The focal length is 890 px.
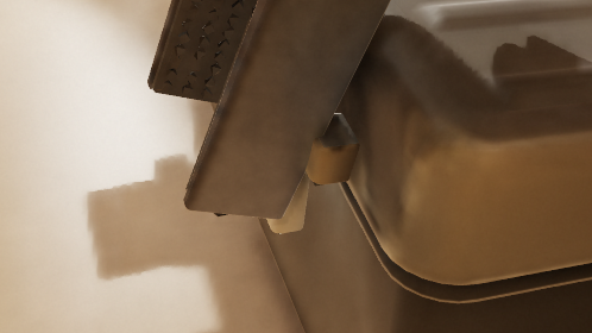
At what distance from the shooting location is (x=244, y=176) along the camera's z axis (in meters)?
0.210

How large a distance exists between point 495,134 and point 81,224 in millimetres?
214

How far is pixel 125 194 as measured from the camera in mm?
366

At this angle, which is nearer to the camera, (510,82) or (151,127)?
(510,82)

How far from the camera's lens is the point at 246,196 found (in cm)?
21.5

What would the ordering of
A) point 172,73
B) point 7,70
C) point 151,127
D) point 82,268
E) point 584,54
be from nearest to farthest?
point 584,54 → point 172,73 → point 82,268 → point 151,127 → point 7,70

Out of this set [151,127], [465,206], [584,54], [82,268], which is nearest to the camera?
[465,206]

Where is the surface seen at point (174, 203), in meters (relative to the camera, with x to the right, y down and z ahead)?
(-0.050, 0.015, 0.364)

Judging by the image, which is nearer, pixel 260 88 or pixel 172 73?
pixel 260 88

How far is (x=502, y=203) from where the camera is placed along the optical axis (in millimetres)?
179

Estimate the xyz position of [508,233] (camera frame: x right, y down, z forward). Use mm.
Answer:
(43, 14, 184)

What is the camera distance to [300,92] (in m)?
0.198

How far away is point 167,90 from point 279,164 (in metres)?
0.055

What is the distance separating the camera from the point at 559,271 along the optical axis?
19.7 cm

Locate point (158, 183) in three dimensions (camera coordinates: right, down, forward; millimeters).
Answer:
(-58, 7, 373)

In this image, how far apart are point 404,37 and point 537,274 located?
0.200 ft

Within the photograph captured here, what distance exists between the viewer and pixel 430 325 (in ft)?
0.671

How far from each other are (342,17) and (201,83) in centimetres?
7.5

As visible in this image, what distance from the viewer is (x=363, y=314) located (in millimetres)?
237

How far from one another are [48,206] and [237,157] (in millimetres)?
175

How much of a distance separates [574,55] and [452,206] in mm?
53

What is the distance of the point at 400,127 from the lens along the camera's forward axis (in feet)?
0.623

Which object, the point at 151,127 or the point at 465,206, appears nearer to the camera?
the point at 465,206
